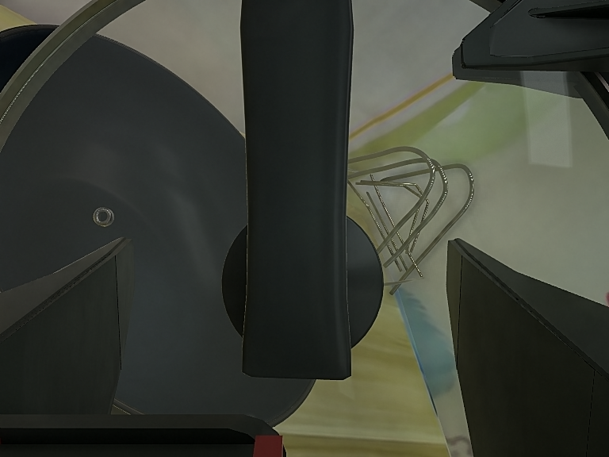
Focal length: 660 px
1. In this image, which is closer: the point at (342,329) or the point at (93,342)?
The point at (93,342)
2. What's the additional depth of the point at (228,308) compared with the point at (584,343)?
6.7 inches
3. What's the camera depth reading for the point at (499,414)?
4.4 inches
4. What is the depth value of the point at (523,407)?
4.0 inches
5. Measure how far the point at (93,342) and the point at (342,329) are from each other.
4.1 inches
6. Give me the direct distance from the point at (228,308) to the point at (499,414).
6.1 inches
7. What's the depth of the point at (480,332) in this frame?
4.8 inches
